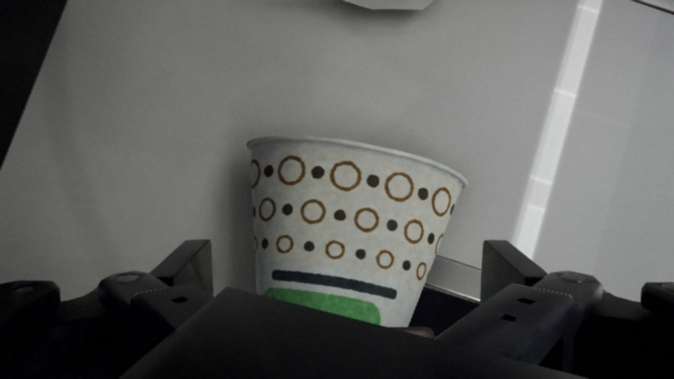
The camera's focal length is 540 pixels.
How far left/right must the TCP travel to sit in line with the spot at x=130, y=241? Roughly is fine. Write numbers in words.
left by twelve centimetres
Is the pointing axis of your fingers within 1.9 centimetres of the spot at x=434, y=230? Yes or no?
no
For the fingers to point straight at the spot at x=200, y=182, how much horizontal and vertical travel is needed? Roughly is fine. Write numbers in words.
left by eight centimetres; up by one centimetre
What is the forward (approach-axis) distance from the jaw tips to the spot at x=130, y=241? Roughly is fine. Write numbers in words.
twelve centimetres
